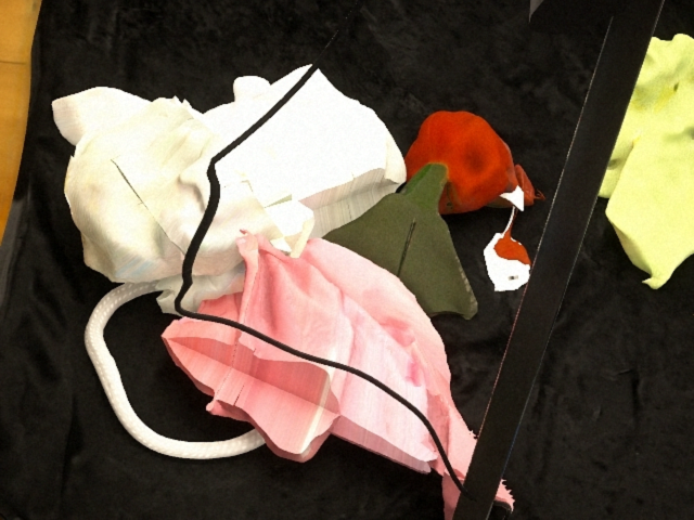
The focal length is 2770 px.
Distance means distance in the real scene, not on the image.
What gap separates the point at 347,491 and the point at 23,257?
0.304 m

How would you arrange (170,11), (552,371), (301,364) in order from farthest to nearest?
(170,11), (552,371), (301,364)

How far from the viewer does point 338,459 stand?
2002mm

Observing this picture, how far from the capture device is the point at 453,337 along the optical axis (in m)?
2.073

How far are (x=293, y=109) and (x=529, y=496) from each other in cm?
35.5

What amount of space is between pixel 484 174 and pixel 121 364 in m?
0.311

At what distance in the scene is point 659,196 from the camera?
7.018ft

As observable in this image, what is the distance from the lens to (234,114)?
210.7 centimetres

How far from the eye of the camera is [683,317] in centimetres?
211.5

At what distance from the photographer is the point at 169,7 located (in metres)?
2.220

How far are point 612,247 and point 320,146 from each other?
0.798 feet

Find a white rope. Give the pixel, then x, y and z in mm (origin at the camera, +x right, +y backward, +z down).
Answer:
(131, 419), at (-155, -1988, 115)

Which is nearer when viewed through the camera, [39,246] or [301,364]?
[301,364]

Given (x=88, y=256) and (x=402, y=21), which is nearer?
(x=88, y=256)

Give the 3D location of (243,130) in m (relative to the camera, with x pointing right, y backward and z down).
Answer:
(-0.078, -2.090, -0.098)

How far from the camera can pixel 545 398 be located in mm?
2053

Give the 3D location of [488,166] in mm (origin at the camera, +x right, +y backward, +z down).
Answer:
(107, -2099, -71)

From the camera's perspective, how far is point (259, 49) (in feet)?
7.247
